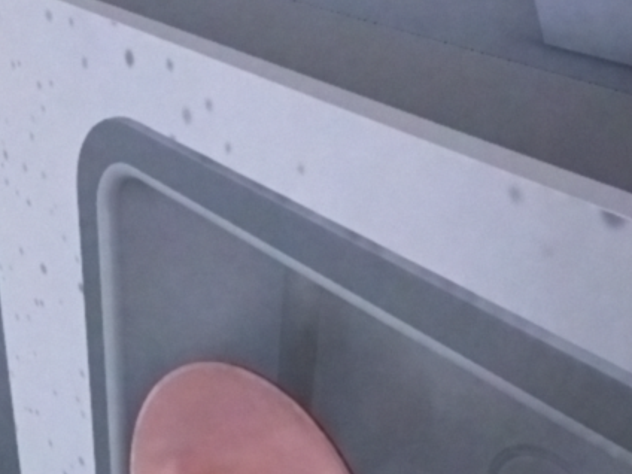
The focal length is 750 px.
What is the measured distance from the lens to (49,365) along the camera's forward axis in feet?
0.92

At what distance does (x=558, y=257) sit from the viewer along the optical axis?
4.43 inches

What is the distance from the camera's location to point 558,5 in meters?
0.25

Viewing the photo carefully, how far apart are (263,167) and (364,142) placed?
0.102 feet

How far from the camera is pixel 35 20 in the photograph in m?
0.22

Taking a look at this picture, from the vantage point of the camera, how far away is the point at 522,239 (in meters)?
0.12

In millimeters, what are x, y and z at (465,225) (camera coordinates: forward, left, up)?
(125, -25, 2)

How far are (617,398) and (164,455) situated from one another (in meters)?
0.16

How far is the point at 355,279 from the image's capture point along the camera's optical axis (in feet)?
0.47

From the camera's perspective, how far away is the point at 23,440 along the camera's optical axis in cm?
32.2

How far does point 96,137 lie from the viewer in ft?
0.68

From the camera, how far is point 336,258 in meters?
0.15

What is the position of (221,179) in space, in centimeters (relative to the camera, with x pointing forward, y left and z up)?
(16.9, 2.0, 1.2)

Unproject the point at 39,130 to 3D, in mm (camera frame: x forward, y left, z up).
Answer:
(237, 82, 31)
